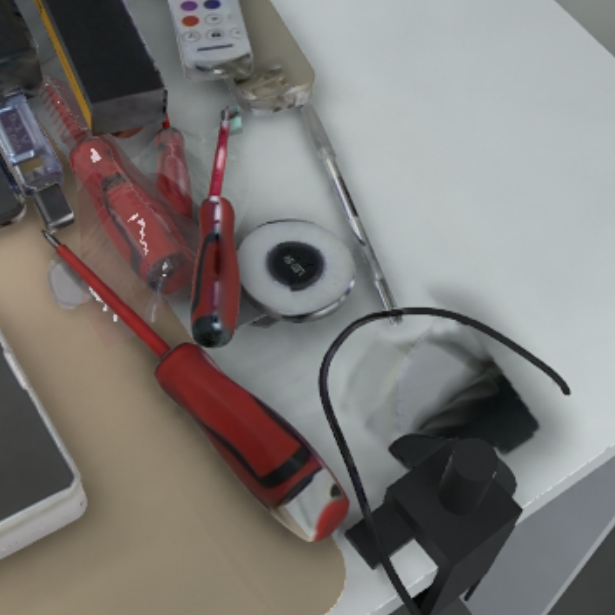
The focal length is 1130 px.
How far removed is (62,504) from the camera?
1.570 feet

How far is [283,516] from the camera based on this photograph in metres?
0.484

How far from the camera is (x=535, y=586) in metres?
1.069

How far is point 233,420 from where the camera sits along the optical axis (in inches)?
19.87

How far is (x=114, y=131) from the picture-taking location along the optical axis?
584mm

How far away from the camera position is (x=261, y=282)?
21.43 inches

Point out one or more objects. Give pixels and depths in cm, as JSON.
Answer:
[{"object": "clear blue usb meter", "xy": [16, 123], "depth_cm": 59.9}, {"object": "red screwdriver", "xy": [266, 437], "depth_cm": 49.7}, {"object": "white remote", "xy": [224, 39], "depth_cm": 62.3}]

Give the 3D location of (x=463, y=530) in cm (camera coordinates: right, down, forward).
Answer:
(6.8, 9.7, 49.2)

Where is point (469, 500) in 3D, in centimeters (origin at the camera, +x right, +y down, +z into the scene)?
(6.9, 8.3, 48.2)

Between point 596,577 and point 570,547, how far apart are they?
0.336 metres

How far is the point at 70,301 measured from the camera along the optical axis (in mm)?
555

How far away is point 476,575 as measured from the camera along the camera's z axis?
546 millimetres

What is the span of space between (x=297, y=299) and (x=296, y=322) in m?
0.011

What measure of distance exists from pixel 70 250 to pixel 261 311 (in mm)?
99
